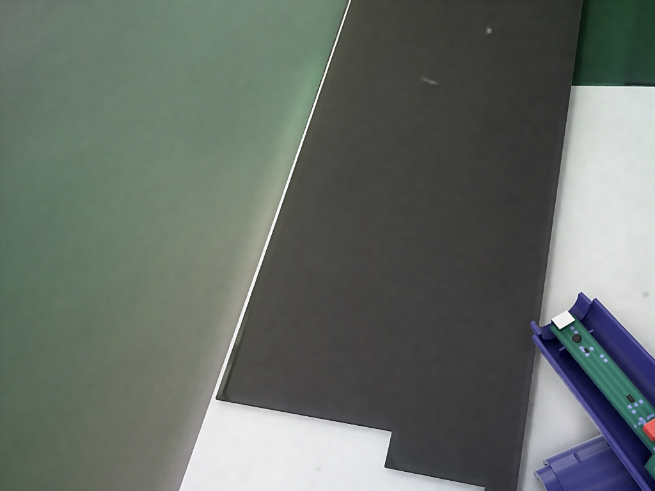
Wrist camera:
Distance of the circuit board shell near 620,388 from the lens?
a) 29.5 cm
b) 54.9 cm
a
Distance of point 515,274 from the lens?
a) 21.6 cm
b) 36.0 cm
b
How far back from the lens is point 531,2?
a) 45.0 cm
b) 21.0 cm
a
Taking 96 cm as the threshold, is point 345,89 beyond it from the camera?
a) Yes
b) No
b
